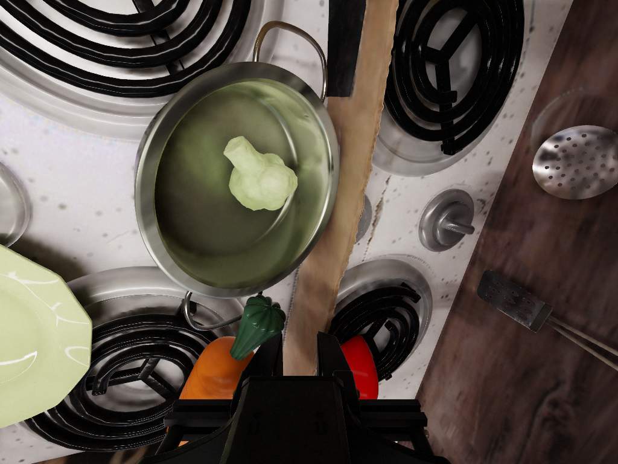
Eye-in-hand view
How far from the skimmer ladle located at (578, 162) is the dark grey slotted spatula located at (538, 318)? 0.102m
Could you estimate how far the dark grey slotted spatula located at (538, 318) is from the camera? 0.188m
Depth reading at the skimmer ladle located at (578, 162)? 0.175m
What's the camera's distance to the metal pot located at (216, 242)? 0.140m
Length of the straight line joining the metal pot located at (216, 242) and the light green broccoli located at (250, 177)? 0.042m
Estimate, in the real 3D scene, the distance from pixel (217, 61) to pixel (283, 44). 0.040m
